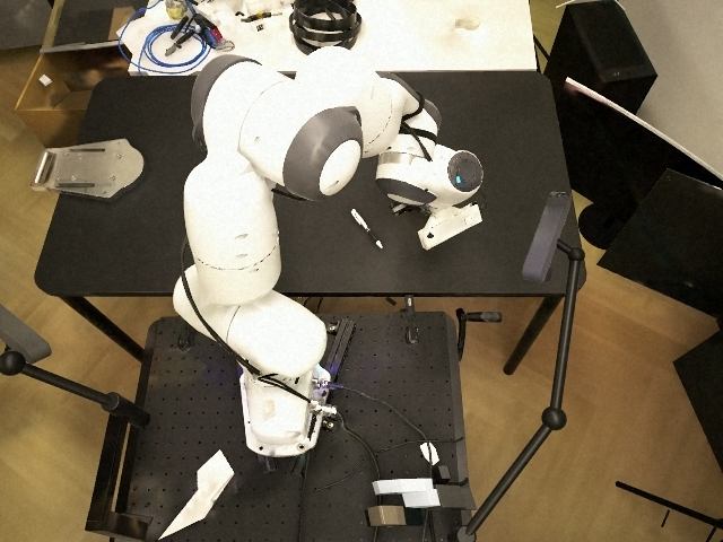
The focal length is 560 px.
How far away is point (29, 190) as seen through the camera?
7.770 feet

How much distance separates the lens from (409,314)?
3.984ft

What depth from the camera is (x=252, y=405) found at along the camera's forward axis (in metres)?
1.046

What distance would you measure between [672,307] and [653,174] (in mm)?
526

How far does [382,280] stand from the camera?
4.256 ft

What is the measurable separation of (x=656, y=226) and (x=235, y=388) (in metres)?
1.399

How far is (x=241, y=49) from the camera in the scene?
1.697 metres

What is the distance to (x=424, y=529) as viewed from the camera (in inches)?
40.90

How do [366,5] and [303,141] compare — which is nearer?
[303,141]

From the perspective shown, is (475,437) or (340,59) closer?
(340,59)

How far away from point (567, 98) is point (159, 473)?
157.7 cm

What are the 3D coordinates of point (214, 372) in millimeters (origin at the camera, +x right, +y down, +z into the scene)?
(-319, 219, 1209)

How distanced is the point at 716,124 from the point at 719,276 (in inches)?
21.02

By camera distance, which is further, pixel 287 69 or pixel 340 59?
pixel 287 69

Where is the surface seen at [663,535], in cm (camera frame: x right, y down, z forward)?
(91.7, 80.4, 169.5)

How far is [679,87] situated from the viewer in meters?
2.083

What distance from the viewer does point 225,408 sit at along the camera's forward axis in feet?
3.844

